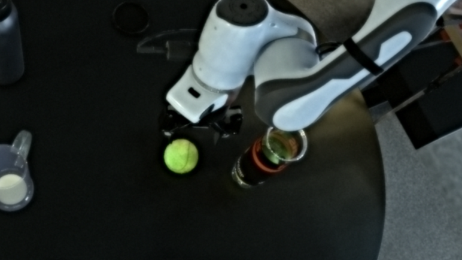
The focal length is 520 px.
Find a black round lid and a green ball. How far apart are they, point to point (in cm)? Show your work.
Black round lid: at (128, 12), depth: about 116.8 cm
Green ball: at (181, 149), depth: about 103.3 cm
Gap across the image: about 33.2 cm
Depth gap = 116.8 - 103.3 = 13.5 cm
Straight-line distance = sqrt(gap across the image^2 + depth gap^2) = sqrt(33.2^2 + 13.5^2) = 35.8 cm
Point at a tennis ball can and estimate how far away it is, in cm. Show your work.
Location: (258, 154)
Opposite edges: (257, 139), (278, 171)
Apparent size = sqrt((278 - 257)^2 + (171 - 139)^2) = 38 px
Real size: about 7.1 cm
Depth = focal length * real size / apparent size = 520 * 7.1 / 38 = 97.2 cm
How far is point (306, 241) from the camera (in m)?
1.10
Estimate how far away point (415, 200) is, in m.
2.06
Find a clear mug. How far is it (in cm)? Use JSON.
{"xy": [12, 166], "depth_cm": 98.4}
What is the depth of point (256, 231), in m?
1.09
